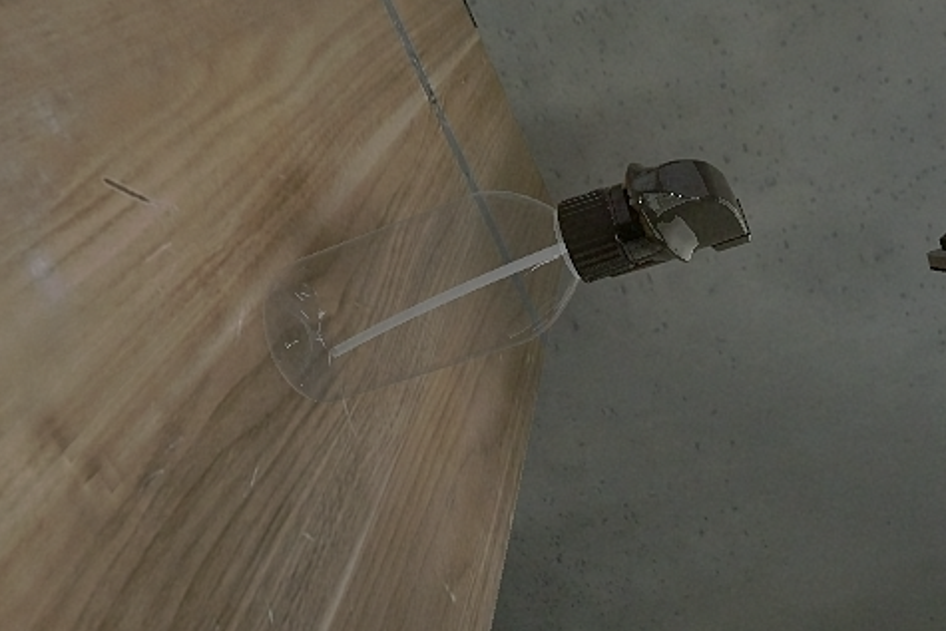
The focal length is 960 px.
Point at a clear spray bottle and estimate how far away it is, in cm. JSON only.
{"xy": [347, 337], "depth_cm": 35.7}
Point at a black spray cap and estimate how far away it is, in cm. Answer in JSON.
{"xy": [678, 200], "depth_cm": 31.1}
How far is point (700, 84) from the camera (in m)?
0.871
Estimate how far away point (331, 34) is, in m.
0.550
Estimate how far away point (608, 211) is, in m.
0.335
